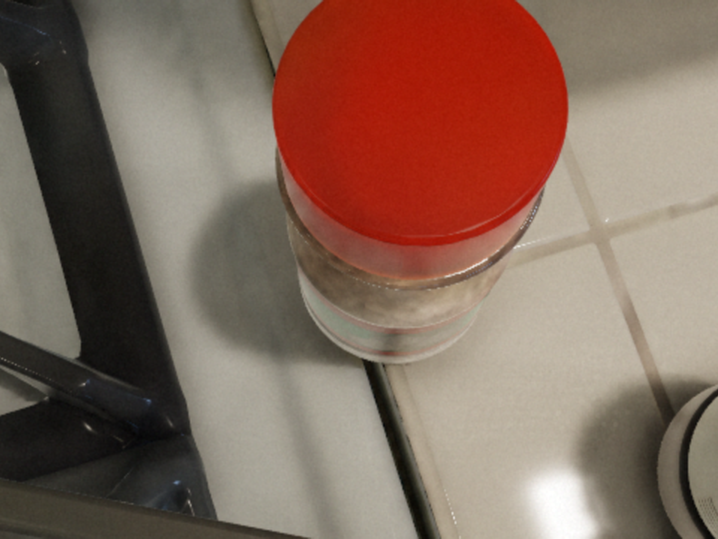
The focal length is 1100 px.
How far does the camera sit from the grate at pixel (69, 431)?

26.2 cm

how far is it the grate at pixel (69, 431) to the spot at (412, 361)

8.4 cm

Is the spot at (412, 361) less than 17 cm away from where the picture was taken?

no

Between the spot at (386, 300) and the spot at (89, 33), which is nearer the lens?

the spot at (386, 300)

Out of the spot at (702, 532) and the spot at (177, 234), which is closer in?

the spot at (702, 532)

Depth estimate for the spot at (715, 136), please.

27.7 cm

